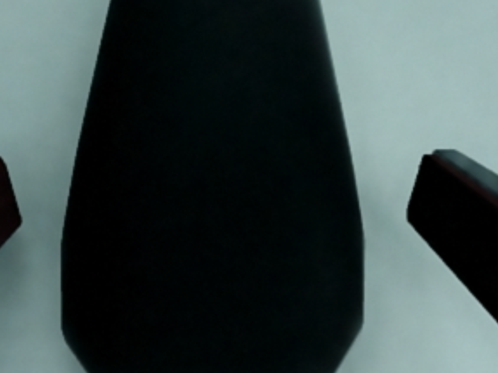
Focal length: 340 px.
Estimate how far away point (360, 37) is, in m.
0.116
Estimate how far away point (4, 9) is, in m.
0.118
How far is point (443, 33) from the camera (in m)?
0.118
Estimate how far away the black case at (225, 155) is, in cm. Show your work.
Actual span ≈ 4.9 cm
Opposite edges: (76, 155), (351, 155)
Span in pixels = 351 - 76 = 275 px
Distance from the camera = focal length · actual span / span in pixels = 340 · 4.9 / 275 = 6.1 cm
